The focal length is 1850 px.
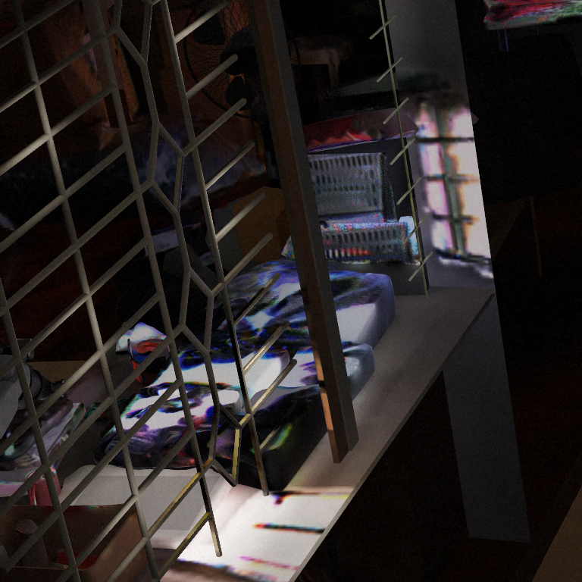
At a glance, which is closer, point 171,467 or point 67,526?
point 67,526

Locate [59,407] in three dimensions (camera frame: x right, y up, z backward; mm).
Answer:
(-516, -259, -4125)

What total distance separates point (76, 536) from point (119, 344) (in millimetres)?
915

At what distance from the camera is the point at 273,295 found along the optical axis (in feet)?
14.741

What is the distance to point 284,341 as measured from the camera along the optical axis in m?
4.332

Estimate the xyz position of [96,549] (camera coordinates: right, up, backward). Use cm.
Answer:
(-39.5, -52.6, -375.9)

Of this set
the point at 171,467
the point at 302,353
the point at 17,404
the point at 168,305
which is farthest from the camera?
the point at 168,305

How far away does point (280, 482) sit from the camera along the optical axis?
3870 mm

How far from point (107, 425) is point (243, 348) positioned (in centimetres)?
36.9

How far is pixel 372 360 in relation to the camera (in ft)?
13.962

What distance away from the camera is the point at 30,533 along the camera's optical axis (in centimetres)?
371.9

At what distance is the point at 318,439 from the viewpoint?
4019 millimetres

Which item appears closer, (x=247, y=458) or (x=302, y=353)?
(x=247, y=458)

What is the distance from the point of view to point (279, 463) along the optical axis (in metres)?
3.853

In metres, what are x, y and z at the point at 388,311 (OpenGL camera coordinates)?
(0.236, -0.050, -4.476)

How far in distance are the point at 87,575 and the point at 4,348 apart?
59.8 centimetres

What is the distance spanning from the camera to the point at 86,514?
373.1cm

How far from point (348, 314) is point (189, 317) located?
0.438 m

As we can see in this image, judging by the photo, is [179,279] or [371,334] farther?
[179,279]

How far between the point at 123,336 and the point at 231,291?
29.8 cm

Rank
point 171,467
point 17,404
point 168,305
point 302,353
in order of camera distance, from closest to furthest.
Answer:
point 17,404 → point 171,467 → point 302,353 → point 168,305

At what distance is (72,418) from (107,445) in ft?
0.408

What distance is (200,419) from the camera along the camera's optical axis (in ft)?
13.356
